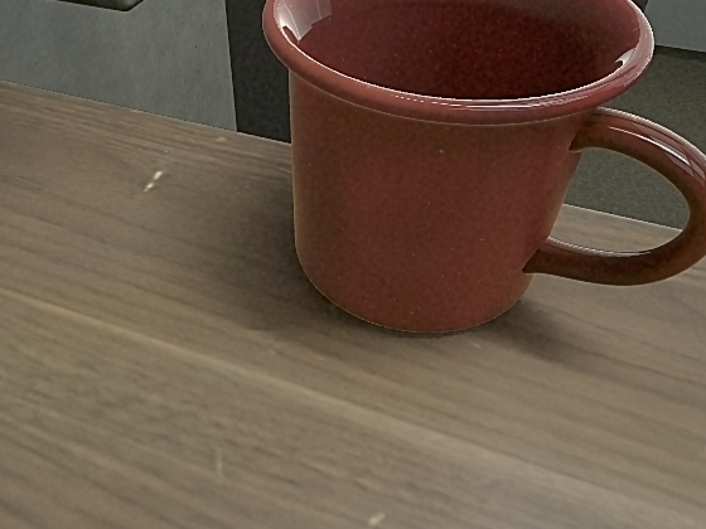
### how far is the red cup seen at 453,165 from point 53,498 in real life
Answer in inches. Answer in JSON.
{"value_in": 4.8}

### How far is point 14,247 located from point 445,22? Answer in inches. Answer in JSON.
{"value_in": 6.3}

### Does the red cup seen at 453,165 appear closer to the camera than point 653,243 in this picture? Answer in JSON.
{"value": true}

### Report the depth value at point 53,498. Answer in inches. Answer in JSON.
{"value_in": 5.7}

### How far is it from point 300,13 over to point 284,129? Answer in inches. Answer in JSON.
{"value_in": 15.0}

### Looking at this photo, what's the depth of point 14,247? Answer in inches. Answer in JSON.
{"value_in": 8.0}

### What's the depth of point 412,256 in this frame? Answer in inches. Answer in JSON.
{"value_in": 6.4}

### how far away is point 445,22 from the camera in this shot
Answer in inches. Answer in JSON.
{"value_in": 7.7}

